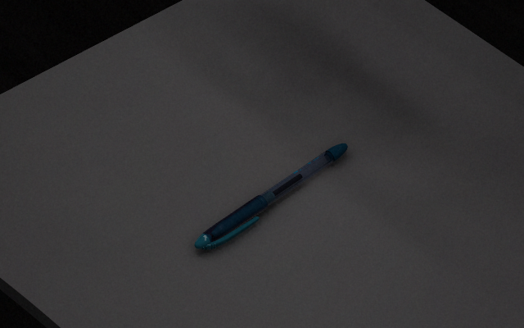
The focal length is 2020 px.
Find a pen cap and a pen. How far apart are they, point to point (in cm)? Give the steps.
Pen cap: pixel (219, 231), depth ≈ 148.6 cm
Pen: pixel (276, 190), depth ≈ 151.5 cm
Difference in the image plane ≈ 5.2 cm
Depth difference = 151.5 − 148.6 = 2.9 cm
Straight-line distance = √(difference in the image plane² + depth difference²) = √(5.2² + 2.9²) = 6.0 cm
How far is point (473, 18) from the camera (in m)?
2.750
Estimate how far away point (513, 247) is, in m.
1.463
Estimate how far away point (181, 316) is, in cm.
144.1
